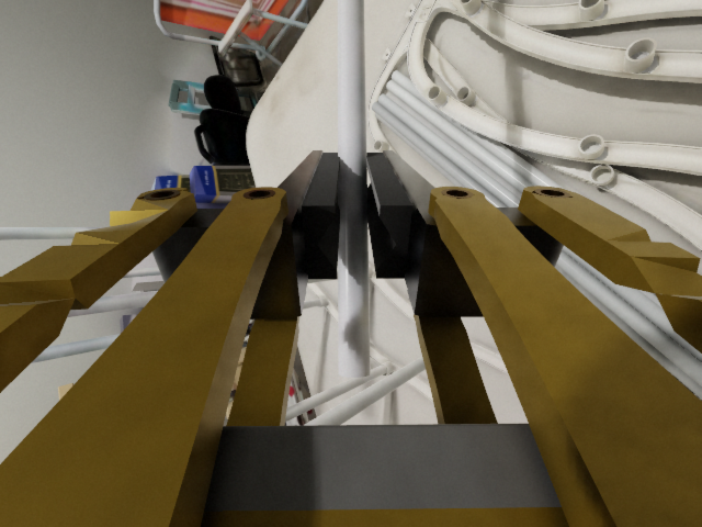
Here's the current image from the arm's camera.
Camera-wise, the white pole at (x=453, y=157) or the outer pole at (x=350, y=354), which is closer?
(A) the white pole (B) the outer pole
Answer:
B
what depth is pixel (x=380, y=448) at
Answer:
0.8 inches.
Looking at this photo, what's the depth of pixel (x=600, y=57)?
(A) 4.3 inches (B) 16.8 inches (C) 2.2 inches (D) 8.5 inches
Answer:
D
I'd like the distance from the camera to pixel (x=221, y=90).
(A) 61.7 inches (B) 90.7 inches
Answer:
A
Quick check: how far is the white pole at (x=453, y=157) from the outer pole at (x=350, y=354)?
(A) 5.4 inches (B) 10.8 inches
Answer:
B
